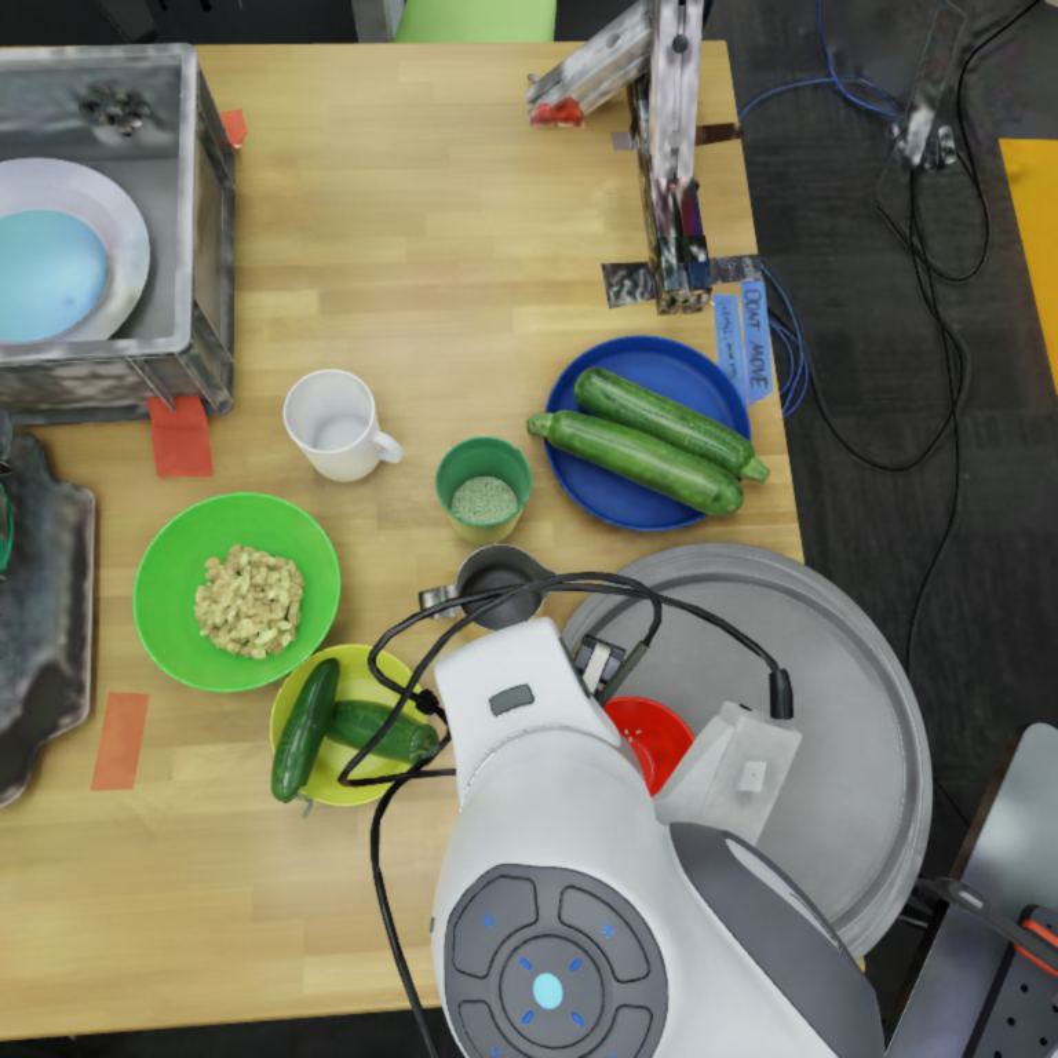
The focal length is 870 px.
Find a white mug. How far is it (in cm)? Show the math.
Pixel: (331, 412)
Opposite edges: (308, 374), (365, 475)
Span in pixels = √((365 − 308)² + (475 − 374)²) = 116 px
True span ≈ 10.1 cm
Depth = focal length × true span / span in pixels = 870 × 10.1 / 116 = 75.8 cm
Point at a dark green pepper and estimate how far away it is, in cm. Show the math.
Pixel: (299, 763)
Opposite edges: (288, 803), (318, 662)
Span in pixels = √((318 − 288)² + (803 − 662)²) = 144 px
True span ≈ 10.8 cm
Depth = focal length × true span / span in pixels = 870 × 10.8 / 144 = 65.2 cm
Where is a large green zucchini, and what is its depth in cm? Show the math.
Pixel: (619, 441)
Opposite edges: (539, 413), (742, 502)
Span in pixels = √((742 − 539)² + (502 − 413)²) = 222 px
True span ≈ 18.9 cm
Depth = focal length × true span / span in pixels = 870 × 18.9 / 222 = 74.1 cm
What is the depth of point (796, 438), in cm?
162.1
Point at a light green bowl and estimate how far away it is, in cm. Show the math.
Pixel: (218, 528)
Opposite edges: (132, 592), (340, 592)
Span in pixels = 340 − 132 = 208 px
True span ≈ 15.8 cm
Depth = focal length × true span / span in pixels = 870 × 15.8 / 208 = 66.1 cm
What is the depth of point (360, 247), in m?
0.836
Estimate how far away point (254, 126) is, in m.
0.869
